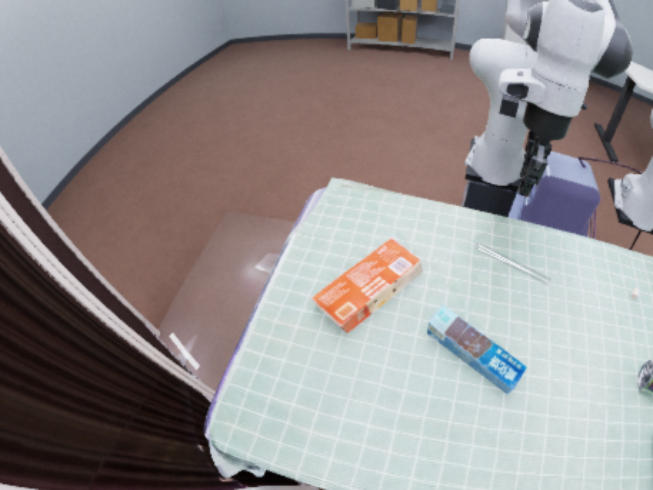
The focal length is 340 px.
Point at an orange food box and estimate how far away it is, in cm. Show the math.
Location: (353, 293)
Edge pixels: (354, 265), (384, 302)
Size in pixels = √((384 − 354)² + (302 − 265)²) = 48 px
Actual size ≈ 9.6 cm
Depth = focal length × actual size ÷ size in pixels = 340 × 9.6 ÷ 48 = 68.0 cm
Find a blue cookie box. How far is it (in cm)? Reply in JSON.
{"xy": [506, 370], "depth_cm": 56.4}
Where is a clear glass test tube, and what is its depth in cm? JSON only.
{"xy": [512, 265], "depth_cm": 73.3}
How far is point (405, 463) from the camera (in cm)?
52.0
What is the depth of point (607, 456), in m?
0.491
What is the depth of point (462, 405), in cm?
57.7
